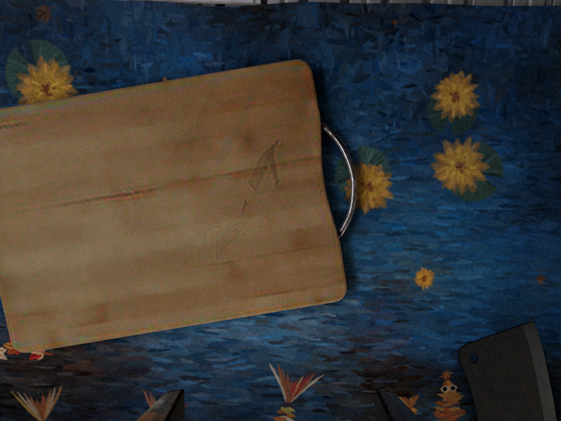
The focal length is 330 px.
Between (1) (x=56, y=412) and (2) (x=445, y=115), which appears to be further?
(1) (x=56, y=412)

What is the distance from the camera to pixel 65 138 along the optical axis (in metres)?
0.32

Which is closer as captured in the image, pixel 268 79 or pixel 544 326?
pixel 268 79

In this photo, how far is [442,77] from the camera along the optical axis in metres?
0.32

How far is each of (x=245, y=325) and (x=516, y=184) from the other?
310mm

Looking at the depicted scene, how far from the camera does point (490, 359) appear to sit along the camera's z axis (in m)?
0.34

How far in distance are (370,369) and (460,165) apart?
0.23 meters

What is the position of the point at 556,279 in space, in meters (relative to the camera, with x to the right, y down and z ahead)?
(0.283, 0.071, 0.336)

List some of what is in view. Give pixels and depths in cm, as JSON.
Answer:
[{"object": "wooden cutting board", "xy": [193, 198], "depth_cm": 31.8}, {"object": "knife", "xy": [498, 389], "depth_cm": 34.1}]

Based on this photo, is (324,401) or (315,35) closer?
(315,35)

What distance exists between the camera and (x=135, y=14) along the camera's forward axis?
1.060ft

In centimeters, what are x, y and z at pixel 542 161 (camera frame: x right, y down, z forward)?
(26.2, -4.9, 32.8)

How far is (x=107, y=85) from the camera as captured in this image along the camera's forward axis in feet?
1.08

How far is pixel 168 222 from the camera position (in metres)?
0.32

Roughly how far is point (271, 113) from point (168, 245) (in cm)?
15.9

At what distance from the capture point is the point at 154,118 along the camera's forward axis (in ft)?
1.03

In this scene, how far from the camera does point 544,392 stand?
340 millimetres

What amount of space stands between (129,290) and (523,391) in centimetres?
41.3
